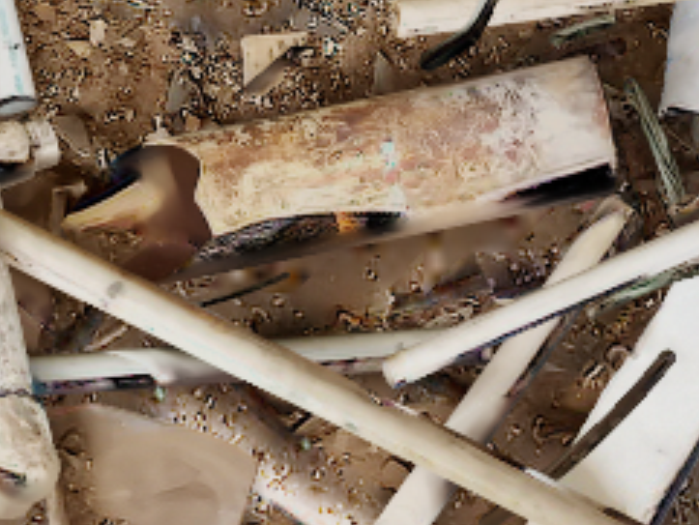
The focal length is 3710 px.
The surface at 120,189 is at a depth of 2.2 m.
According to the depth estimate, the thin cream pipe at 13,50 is 2.2 m from the camera.
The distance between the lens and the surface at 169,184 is 2.2 m.
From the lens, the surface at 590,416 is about 2.2 m away.
